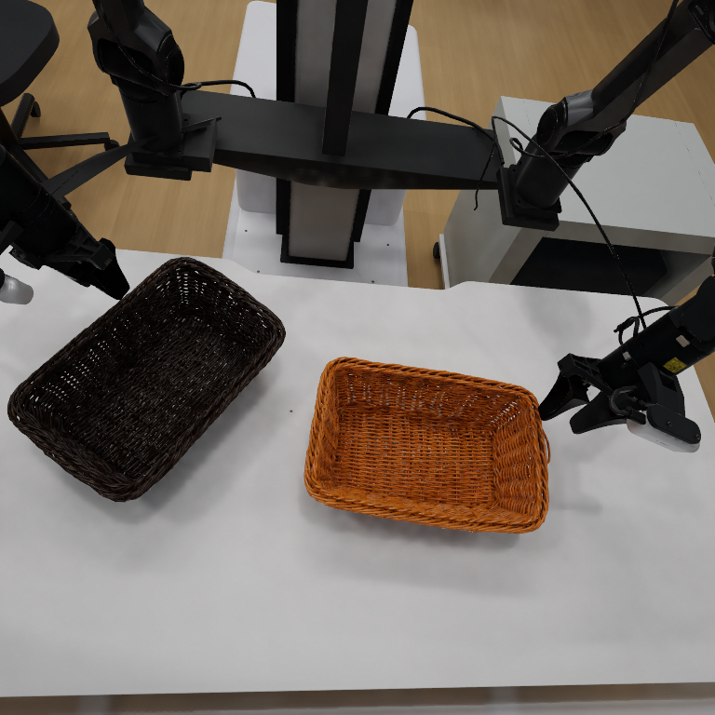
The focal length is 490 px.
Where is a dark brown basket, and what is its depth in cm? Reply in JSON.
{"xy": [66, 450], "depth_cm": 54.2}
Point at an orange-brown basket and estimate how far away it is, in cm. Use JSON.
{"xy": [475, 508], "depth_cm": 63.8}
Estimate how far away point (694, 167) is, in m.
1.329
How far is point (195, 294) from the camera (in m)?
0.703
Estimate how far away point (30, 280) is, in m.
0.736
